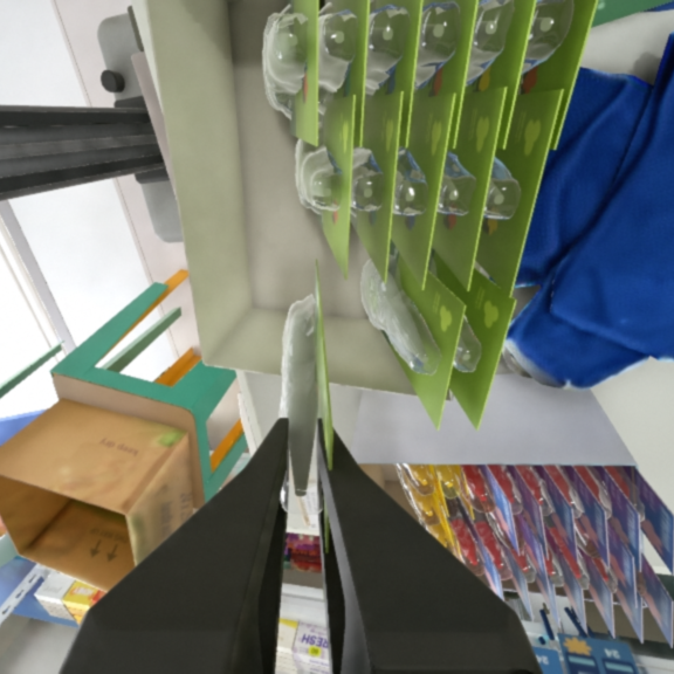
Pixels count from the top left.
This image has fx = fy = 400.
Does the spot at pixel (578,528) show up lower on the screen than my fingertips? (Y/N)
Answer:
Y
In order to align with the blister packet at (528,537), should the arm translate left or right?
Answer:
right
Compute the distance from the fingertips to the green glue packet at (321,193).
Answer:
8.4 cm
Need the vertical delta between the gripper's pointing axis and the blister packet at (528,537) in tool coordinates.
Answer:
down 11.5 cm
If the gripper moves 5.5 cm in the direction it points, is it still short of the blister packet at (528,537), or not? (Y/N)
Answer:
N
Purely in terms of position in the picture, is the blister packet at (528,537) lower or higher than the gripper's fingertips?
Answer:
lower
